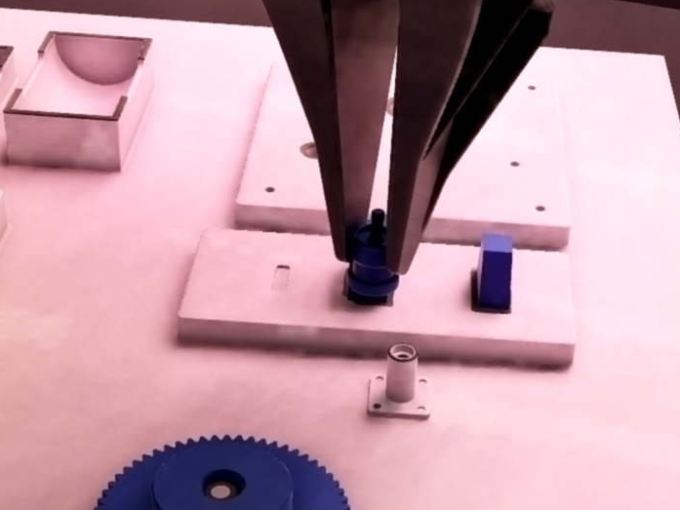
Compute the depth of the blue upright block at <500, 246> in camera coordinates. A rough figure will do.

43 centimetres

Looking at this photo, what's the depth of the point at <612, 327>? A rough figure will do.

45 centimetres

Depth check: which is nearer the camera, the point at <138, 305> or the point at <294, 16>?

The point at <294, 16>

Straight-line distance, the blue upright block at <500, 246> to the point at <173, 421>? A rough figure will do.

11 centimetres

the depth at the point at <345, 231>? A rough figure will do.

37 centimetres

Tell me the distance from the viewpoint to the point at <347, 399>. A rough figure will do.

41 centimetres

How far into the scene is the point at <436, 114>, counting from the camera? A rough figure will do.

34 centimetres

